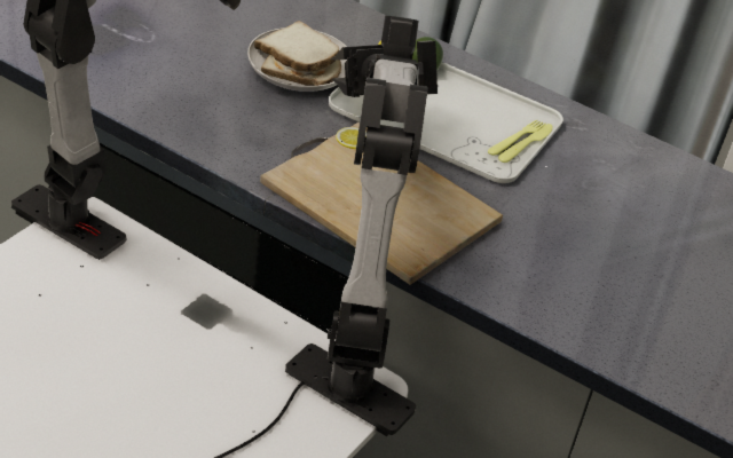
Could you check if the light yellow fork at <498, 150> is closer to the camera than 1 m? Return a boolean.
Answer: False
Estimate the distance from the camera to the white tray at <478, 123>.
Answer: 2.43 m.
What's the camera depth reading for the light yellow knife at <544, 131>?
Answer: 2.43 m.
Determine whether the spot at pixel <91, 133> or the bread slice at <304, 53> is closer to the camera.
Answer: The spot at pixel <91, 133>.
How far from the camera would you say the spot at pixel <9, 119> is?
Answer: 2.50 m.
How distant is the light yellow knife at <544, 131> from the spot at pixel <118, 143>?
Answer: 0.76 m.
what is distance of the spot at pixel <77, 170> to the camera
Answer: 2.13 m.
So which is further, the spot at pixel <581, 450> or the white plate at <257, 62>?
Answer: The white plate at <257, 62>.
